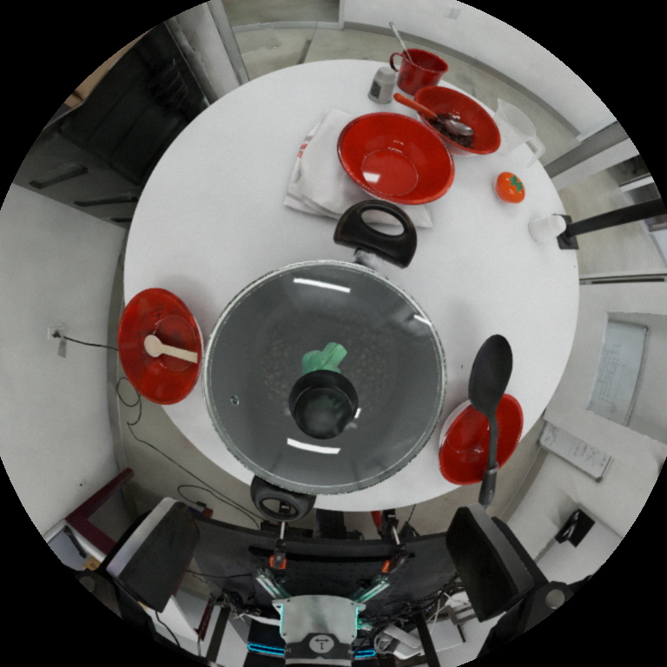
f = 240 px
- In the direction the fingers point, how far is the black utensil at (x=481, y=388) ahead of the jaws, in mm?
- The approach depth from the fingertips to the black utensil at (x=481, y=388) is about 213mm.
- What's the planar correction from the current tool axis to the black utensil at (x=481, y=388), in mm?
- The alignment correction needed for the black utensil at (x=481, y=388) in the end effector's frame is 207mm right and 48mm down.
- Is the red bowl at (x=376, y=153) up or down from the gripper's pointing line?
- For pointing at the red bowl at (x=376, y=153), the required vertical shift in the gripper's frame is up.
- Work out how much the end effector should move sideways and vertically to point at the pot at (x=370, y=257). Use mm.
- Getting the TCP in line with the pot at (x=370, y=257) takes 39mm right and 108mm up.
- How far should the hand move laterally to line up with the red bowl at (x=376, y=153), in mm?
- Seen from the wrist camera, the red bowl at (x=376, y=153) is offset from the fingertips by 69mm right.
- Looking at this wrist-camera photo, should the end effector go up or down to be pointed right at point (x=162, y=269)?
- From the wrist cam's viewpoint, getting the tool on point (x=162, y=269) means going up.
